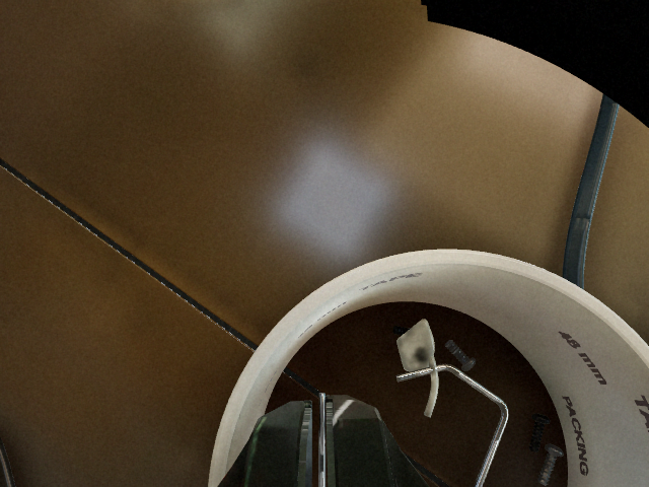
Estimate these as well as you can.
Seen from the camera, the blue-grey cord at <575, 254> lies at a depth of 13.6 cm.
Seen from the camera, the screw at <549, 468> lies at a depth of 12.9 cm.
Seen from the camera, pixel <588, 357> lies at a depth of 10.7 cm.
Seen from the camera, the white tape roll at <578, 333> lies at a depth of 10.3 cm.
Seen from the camera, pixel <574, 392> lies at a depth of 12.2 cm.
Seen from the camera, pixel <553, 332> lies at a depth of 11.2 cm.
Along the camera's viewing axis, pixel <433, 346> is 10.9 cm out.
